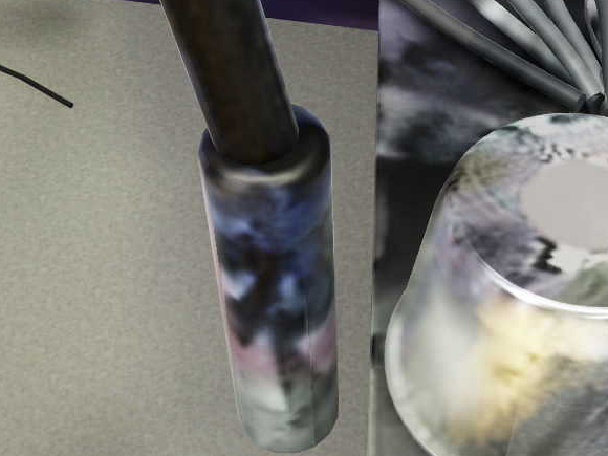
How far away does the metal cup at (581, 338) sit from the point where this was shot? The camera is 0.21 m from the metal cup at (581, 338).
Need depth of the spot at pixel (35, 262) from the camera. 1.39 m, roughly.
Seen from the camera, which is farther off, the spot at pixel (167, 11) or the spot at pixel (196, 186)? Farther: the spot at pixel (196, 186)
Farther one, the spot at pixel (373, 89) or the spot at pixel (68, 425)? That's the spot at pixel (373, 89).
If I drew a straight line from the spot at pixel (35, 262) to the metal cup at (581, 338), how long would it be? My estimate is 1.24 m.
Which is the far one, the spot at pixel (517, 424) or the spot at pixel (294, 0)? Looks like the spot at pixel (294, 0).
